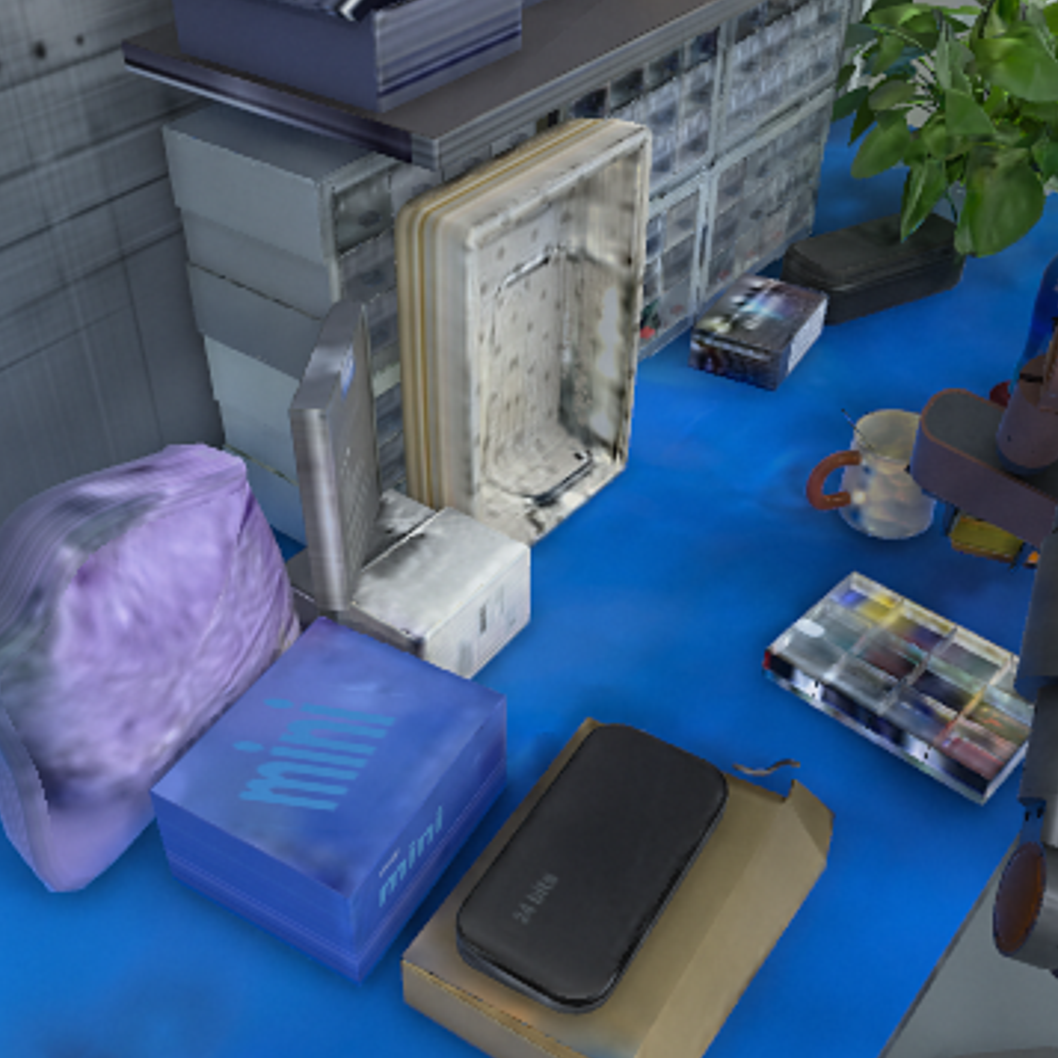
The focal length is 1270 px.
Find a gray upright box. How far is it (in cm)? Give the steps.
Pixel: (336, 413)
Edge pixels: (324, 323), (348, 610)
Span in the image = √((348 − 324)² + (610 − 323)²) = 288 px
True span ≈ 21.9 cm
Depth = focal length × true span ÷ span in the image = 1270 × 21.9 ÷ 288 = 96.6 cm
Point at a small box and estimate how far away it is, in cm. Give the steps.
Pixel: (736, 327)
Edge pixels: (702, 314), (811, 345)
Span in the image = √((811 − 702)² + (345 − 314)²) = 113 px
True span ≈ 12.6 cm
Depth = focal length × true span ÷ span in the image = 1270 × 12.6 ÷ 113 = 141.6 cm
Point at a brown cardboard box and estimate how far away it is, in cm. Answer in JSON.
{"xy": [736, 914], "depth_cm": 80.6}
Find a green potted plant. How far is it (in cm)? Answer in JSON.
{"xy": [976, 176], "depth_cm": 139.3}
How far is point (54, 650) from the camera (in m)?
0.784
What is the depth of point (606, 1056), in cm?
72.4
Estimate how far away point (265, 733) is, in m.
0.878
